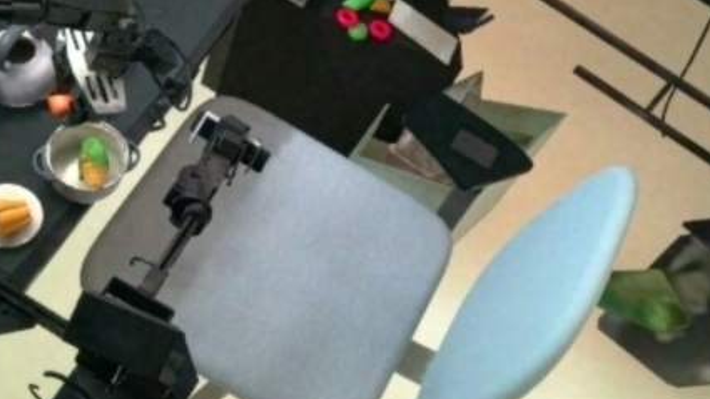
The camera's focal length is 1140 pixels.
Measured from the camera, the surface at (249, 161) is one hundred forty-five centimetres away.
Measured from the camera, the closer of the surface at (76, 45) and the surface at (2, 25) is the surface at (76, 45).
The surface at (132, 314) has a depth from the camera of one hundred fourteen centimetres.
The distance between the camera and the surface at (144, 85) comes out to one hundred seventy-four centimetres.
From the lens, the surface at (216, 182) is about one hundred thirty-one centimetres away.
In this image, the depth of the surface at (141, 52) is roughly one hundred forty-five centimetres.
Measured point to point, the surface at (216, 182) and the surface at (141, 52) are twenty-five centimetres apart.
